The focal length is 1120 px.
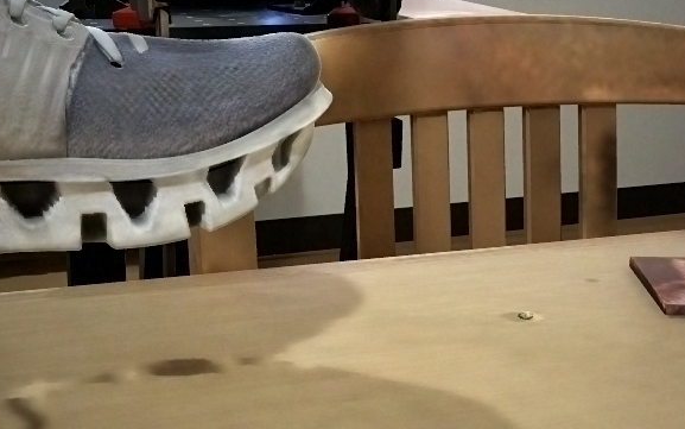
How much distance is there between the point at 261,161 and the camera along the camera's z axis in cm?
42.5

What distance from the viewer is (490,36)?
2.529 ft

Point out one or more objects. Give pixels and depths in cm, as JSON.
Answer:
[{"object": "grey blue shoe", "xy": [103, 134], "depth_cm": 39.5}, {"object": "small red photo coaster", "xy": [682, 284], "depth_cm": 55.9}, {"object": "chair", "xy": [591, 61], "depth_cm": 79.7}]

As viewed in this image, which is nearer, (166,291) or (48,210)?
(48,210)

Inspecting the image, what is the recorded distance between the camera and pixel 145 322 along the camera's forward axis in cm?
51.8

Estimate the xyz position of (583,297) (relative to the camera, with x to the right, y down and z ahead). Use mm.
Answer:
(120, 41, 557)

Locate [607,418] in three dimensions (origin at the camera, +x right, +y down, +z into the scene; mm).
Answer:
(101, 78, 428)

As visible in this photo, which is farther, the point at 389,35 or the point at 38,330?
the point at 389,35

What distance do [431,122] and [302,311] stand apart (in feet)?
0.879

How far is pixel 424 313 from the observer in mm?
534

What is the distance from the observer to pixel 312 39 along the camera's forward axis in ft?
2.332

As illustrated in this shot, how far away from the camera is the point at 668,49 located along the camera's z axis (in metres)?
0.809

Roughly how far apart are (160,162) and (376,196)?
35.8 cm

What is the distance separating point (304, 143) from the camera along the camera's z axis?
444 mm

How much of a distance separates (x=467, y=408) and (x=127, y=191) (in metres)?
0.154

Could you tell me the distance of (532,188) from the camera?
0.801m

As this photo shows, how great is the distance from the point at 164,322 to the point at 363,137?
0.866 ft

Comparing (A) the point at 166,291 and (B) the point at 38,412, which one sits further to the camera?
(A) the point at 166,291
